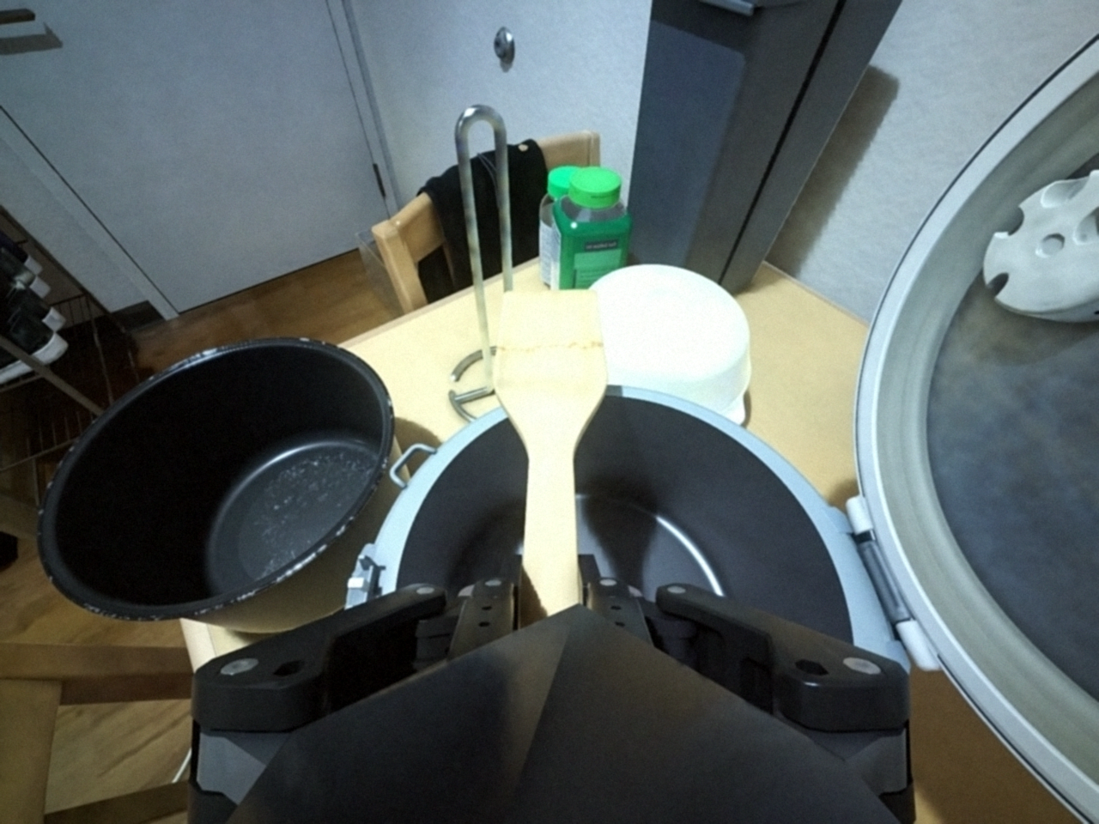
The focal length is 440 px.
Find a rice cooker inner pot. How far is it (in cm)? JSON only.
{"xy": [274, 518], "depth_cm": 44.1}
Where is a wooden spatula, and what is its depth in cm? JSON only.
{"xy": [549, 353], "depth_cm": 23.3}
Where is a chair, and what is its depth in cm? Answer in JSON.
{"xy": [417, 236], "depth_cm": 63.2}
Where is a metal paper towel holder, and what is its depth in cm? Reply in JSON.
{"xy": [461, 126], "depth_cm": 30.8}
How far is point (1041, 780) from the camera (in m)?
0.151
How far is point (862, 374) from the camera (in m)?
0.237
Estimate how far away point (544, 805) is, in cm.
2.2
